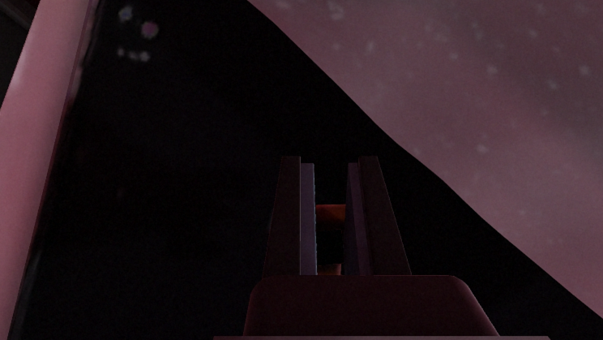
Query: Compute the depth of the surface at x=175, y=335 in camera coordinates. Roughly is fine.
Result: Around 0.16 metres
Query: The surface at x=386, y=191 is how far from the surface at x=203, y=144? Roughly is fine.
Result: Around 0.07 metres
Query: Camera-to-surface at x=188, y=141 range? Roughly is fine.
Result: Around 0.17 metres
Query: Next, the distance between the surface at x=175, y=335 and the surface at x=343, y=200. Roughly is fine.
Result: Around 0.06 metres
